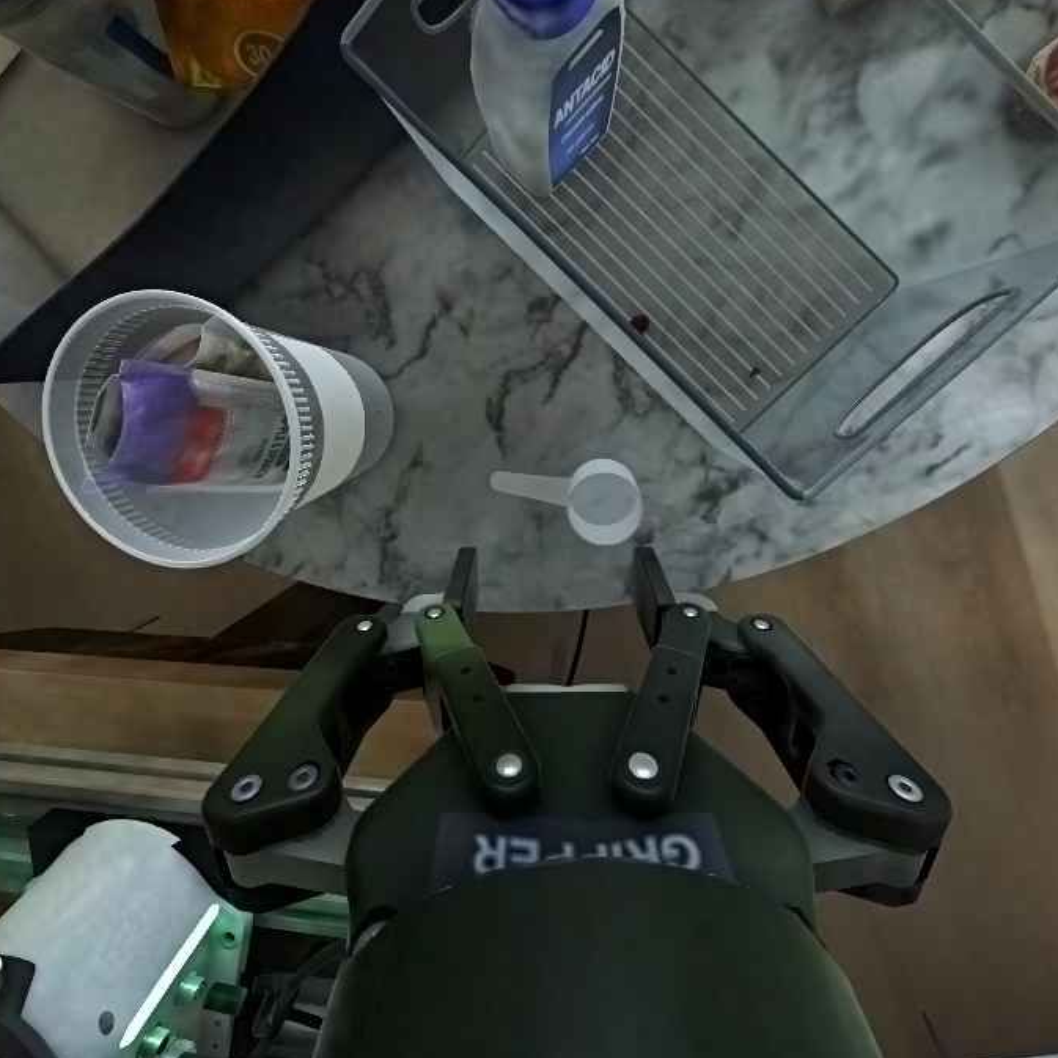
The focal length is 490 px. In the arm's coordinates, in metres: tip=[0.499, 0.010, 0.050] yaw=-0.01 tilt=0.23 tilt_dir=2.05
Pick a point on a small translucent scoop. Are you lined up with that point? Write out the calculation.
Small translucent scoop: at (617, 510)
Where the gripper would land: (566, 507)
Error right in the image ≈ 0.029 m
Error up in the image ≈ -0.001 m
Image right, in the arm's axes = (cos(yaw), sin(yaw)) = (cos(-0.01), sin(-0.01)) = (1.000, -0.010)
Image up, in the arm's axes = (-sin(yaw), cos(yaw)) = (0.010, 1.000)
Move = error right × image right + error up × image up = 0.029 × (1.000, -0.010) + (-0.001) × (0.010, 1.000) = (0.029, -0.001) m
Target = tip + move = (0.499, 0.010) + (0.029, -0.001) = (0.528, 0.009) m
Length of the move = √(0.029² + (-0.001)²) = 0.029 m
Lined up (within 0.02 m)? 0.029 ≥ 0.02, so no
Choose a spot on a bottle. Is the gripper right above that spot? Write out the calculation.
Bottle: at (524, 85)
Where the gripper would land: (566, 507)
Error right in the image ≈ -0.015 m
Error up in the image ≈ 0.188 m
Image right, in the arm's axes = (cos(yaw), sin(yaw)) = (cos(-0.01), sin(-0.01)) = (1.000, -0.010)
Image up, in the arm's axes = (-sin(yaw), cos(yaw)) = (0.010, 1.000)
Move = error right × image right + error up × image up = -0.015 × (1.000, -0.010) + 0.188 × (0.010, 1.000) = (-0.013, 0.188) m
Target = tip + move = (0.499, 0.010) + (-0.013, 0.188) = (0.486, 0.198) m
Length of the move = √((-0.013)² + 0.188²) = 0.188 m
Lined up (within 0.02 m)? 0.188 ≥ 0.02, so no
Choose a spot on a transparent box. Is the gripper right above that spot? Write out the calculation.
Transparent box: at (789, 32)
Where the gripper would land: (566, 507)
Error right in the image ≈ 0.098 m
Error up in the image ≈ 0.222 m
Image right, in the arm's axes = (cos(yaw), sin(yaw)) = (cos(-0.01), sin(-0.01)) = (1.000, -0.010)
Image up, in the arm's axes = (-sin(yaw), cos(yaw)) = (0.010, 1.000)
Move = error right × image right + error up × image up = 0.098 × (1.000, -0.010) + 0.222 × (0.010, 1.000) = (0.100, 0.221) m
Target = tip + move = (0.499, 0.010) + (0.100, 0.221) = (0.599, 0.231) m
Length of the move = √(0.100² + 0.221²) = 0.243 m
Lined up (within 0.02 m)? 0.243 ≥ 0.02, so no
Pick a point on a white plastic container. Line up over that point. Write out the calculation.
White plastic container: at (326, 403)
Where the gripper would land: (566, 507)
Error right in the image ≈ -0.113 m
Error up in the image ≈ 0.061 m
Image right, in the arm's axes = (cos(yaw), sin(yaw)) = (cos(-0.01), sin(-0.01)) = (1.000, -0.010)
Image up, in the arm's axes = (-sin(yaw), cos(yaw)) = (0.010, 1.000)
Move = error right × image right + error up × image up = -0.113 × (1.000, -0.010) + 0.061 × (0.010, 1.000) = (-0.112, 0.062) m
Target = tip + move = (0.499, 0.010) + (-0.112, 0.062) = (0.387, 0.072) m
Length of the move = √((-0.112)² + 0.062²) = 0.128 m
Lined up to begin with (within 0.02 m)? 0.128 ≥ 0.02, so no
